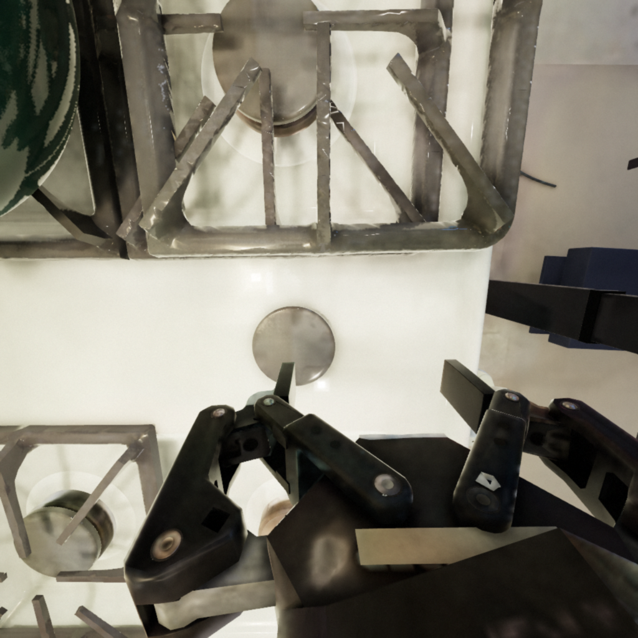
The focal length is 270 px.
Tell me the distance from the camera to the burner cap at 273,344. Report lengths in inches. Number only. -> 8.5
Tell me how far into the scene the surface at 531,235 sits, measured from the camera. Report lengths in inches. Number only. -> 43.2
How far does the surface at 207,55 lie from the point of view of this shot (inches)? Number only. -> 8.1
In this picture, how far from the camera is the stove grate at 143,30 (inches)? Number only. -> 5.8
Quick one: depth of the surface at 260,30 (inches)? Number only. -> 7.0
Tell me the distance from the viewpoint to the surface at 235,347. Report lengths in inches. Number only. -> 8.8
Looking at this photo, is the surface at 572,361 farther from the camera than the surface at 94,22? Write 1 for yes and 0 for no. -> 1
